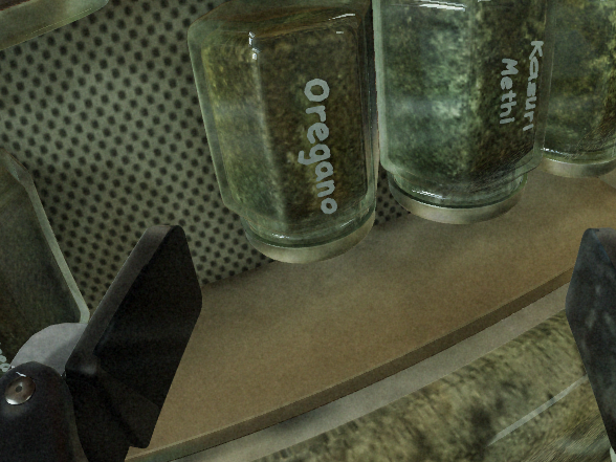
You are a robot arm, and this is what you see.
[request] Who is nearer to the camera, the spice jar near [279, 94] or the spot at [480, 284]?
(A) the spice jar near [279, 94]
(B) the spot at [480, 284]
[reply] (A)
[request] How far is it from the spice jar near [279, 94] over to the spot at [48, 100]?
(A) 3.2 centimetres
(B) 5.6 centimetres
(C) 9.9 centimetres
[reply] (C)
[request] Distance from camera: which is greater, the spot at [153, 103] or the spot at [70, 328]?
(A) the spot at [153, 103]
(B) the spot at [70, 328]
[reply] (A)
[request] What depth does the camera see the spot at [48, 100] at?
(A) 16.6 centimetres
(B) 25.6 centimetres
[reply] (A)
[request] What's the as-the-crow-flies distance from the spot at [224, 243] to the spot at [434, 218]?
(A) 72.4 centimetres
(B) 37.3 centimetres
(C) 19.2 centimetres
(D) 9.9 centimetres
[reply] (D)
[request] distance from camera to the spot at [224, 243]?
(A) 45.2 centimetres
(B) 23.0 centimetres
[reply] (B)
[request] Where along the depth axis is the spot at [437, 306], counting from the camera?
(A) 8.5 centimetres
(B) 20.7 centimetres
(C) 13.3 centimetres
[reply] (B)
